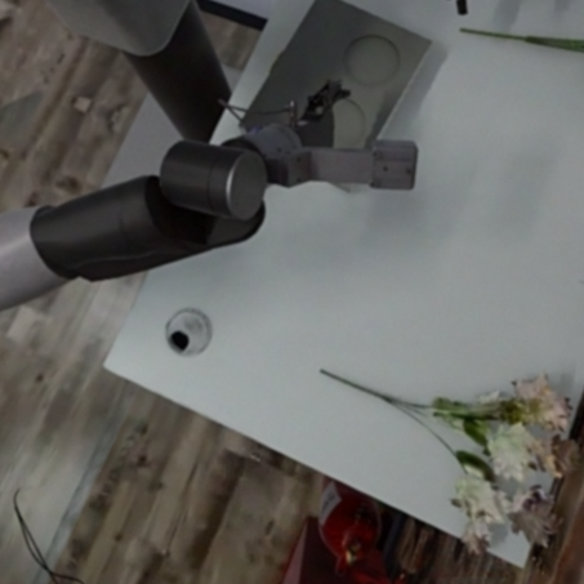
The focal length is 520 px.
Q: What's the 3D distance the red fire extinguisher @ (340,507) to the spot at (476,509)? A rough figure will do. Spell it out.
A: fifty-two centimetres
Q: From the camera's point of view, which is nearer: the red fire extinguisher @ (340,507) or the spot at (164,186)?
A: the spot at (164,186)
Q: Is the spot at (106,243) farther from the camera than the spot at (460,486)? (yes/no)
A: no
